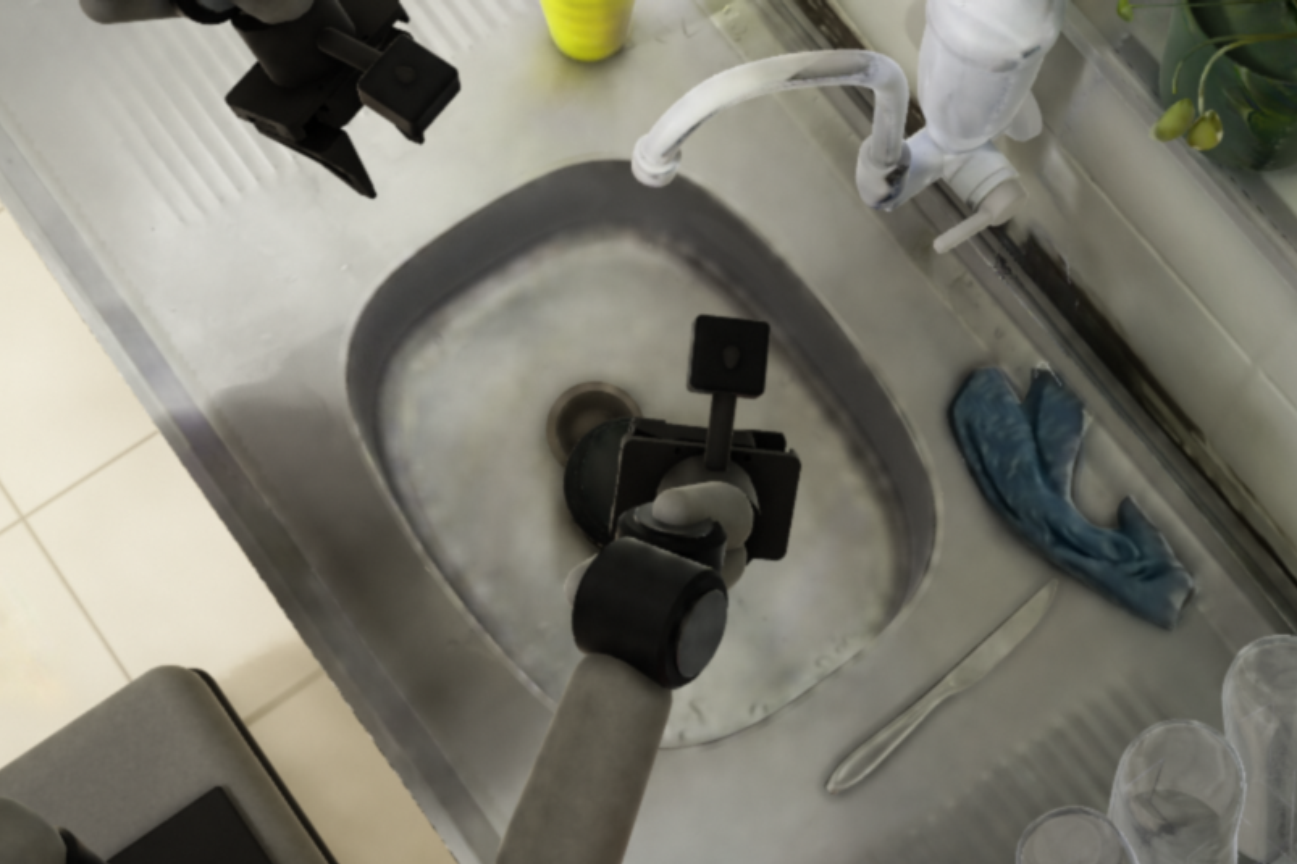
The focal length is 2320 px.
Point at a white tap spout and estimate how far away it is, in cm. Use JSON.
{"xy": [889, 79], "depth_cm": 120.2}
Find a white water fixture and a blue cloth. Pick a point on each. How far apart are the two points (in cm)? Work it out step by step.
White water fixture: pixel (987, 50), depth ≈ 121.9 cm
Blue cloth: pixel (1023, 435), depth ≈ 149.3 cm
Gap in the image plane ≈ 20.8 cm
Depth gap = 149.3 − 121.9 = 27.4 cm
Straight-line distance = √(gap in the image plane² + depth gap²) = √(20.8² + 27.4²) = 34.4 cm
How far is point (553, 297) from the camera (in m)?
1.651
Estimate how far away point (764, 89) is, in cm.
114.2
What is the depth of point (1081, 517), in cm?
147.7
